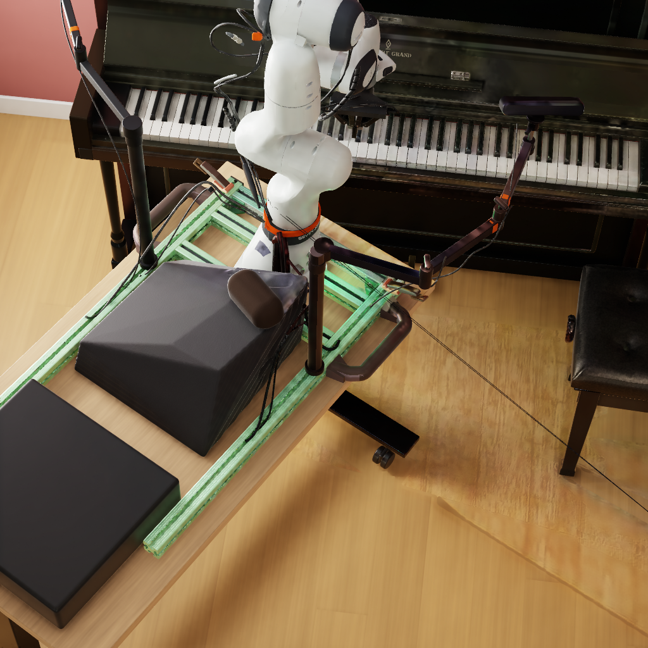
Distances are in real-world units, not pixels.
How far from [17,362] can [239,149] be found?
2.188ft

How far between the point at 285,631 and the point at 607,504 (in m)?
0.896

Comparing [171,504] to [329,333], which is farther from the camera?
[329,333]

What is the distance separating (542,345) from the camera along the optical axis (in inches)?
169.35

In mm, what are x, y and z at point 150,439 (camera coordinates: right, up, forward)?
(-359, -240, 3244)

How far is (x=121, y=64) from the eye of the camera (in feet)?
12.335

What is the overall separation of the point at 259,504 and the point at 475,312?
84.5cm

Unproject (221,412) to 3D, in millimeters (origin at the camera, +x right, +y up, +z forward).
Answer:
(-209, -179, 3179)

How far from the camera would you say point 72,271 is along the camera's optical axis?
4428 mm

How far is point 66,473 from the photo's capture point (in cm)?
309.2

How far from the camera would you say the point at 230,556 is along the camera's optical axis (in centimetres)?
392.7

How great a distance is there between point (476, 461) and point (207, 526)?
1150 mm

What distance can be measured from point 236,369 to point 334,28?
0.706m

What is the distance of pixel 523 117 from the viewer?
12.228 feet

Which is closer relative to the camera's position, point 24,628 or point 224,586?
point 24,628

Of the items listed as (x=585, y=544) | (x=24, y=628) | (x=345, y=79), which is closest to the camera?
(x=24, y=628)

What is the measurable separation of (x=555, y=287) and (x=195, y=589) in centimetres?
134.7

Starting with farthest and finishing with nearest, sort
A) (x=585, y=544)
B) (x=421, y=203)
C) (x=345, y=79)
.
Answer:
(x=421, y=203) → (x=585, y=544) → (x=345, y=79)

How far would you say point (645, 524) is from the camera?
3.991 meters

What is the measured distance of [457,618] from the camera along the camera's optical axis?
12.592 feet

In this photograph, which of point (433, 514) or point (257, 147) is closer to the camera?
point (257, 147)

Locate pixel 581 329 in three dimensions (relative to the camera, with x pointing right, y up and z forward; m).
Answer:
(0.619, -0.013, 3.751)

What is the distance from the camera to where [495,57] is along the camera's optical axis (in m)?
3.686
